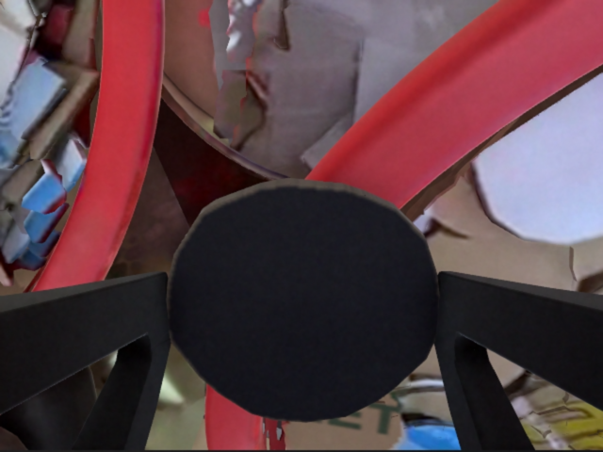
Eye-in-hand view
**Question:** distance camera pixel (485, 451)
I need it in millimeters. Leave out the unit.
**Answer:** 22

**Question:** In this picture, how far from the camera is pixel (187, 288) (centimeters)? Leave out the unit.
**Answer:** 9.9

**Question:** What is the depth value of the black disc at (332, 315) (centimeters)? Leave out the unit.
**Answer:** 10.1

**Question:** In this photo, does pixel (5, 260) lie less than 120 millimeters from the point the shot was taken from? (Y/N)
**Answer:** N

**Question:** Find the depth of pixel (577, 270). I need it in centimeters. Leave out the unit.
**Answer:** 17.5

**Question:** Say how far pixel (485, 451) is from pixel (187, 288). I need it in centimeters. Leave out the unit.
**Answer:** 8.3

